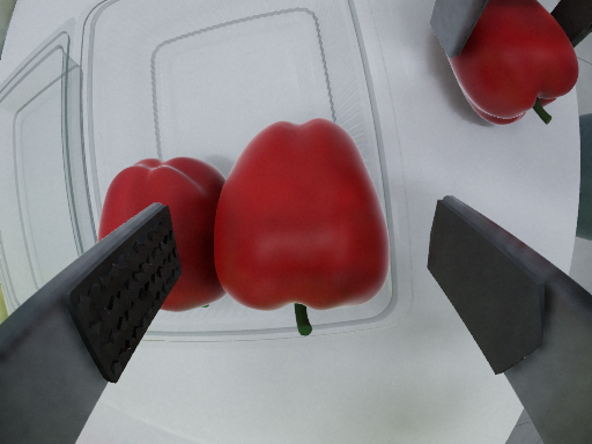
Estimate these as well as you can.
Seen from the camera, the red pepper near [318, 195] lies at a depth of 4.2 in.
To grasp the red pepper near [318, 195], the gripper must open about 2.7 in.
